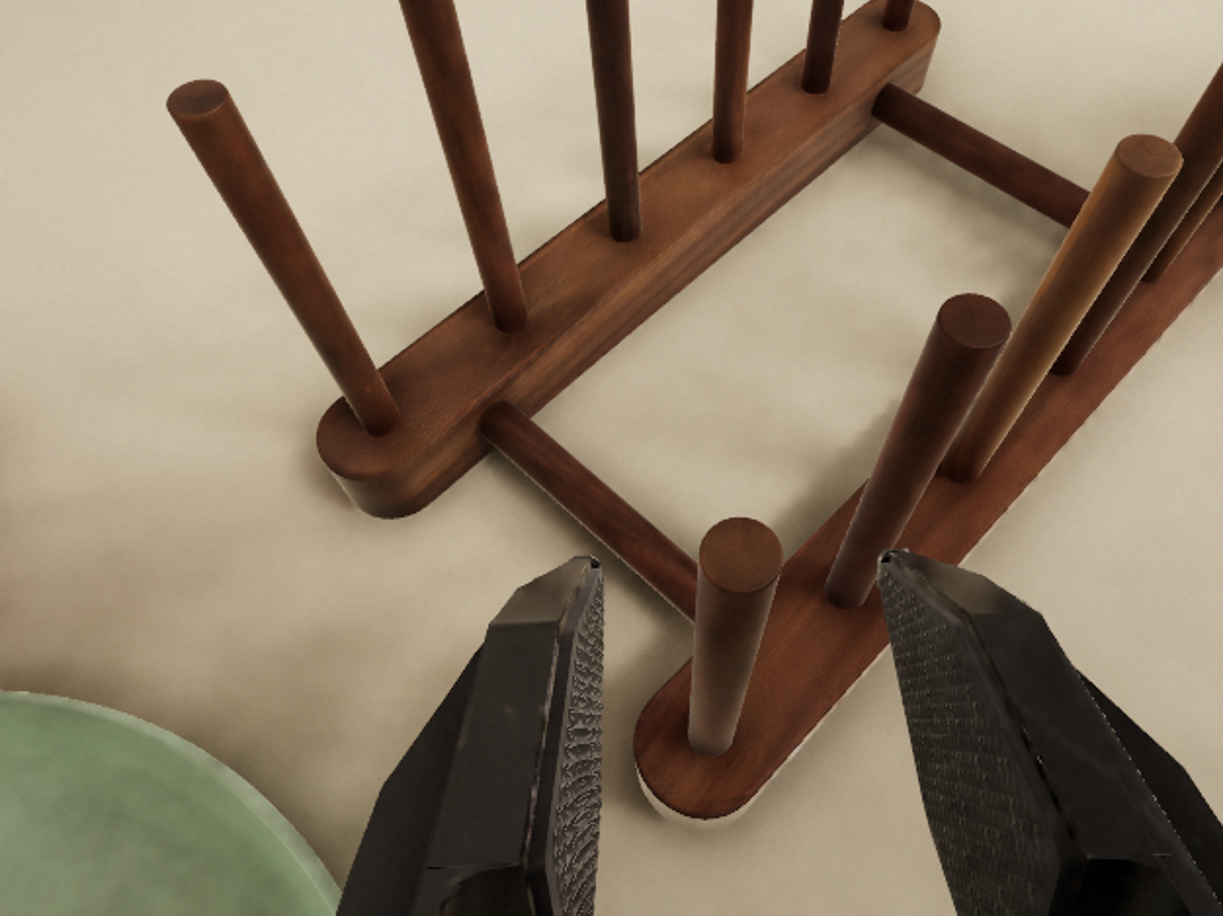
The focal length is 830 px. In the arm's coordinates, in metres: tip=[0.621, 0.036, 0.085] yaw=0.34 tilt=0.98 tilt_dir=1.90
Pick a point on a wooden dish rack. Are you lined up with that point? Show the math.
Wooden dish rack: pixel (538, 307)
Where the gripper would land if lowered vertically: (730, 680)
Gap right in the picture ~ -0.040 m
Gap up in the picture ~ 0.088 m
Picture right, in the arm's axes = (cos(yaw), sin(yaw)) = (cos(0.34), sin(0.34)) = (0.943, 0.333)
Picture up, in the arm's axes = (-sin(yaw), cos(yaw)) = (-0.333, 0.943)
Move = gap right * picture right + gap up * picture up = -0.040 * (0.943, 0.333) + 0.088 * (-0.333, 0.943) = (-0.067, 0.070) m
Target = tip + move = (0.621, 0.036) + (-0.067, 0.070) = (0.554, 0.106) m
Length of the move = sqrt((-0.067)**2 + 0.070**2) = 0.097 m
Lined up (within 0.02 m)? 0.097 >= 0.02, so no
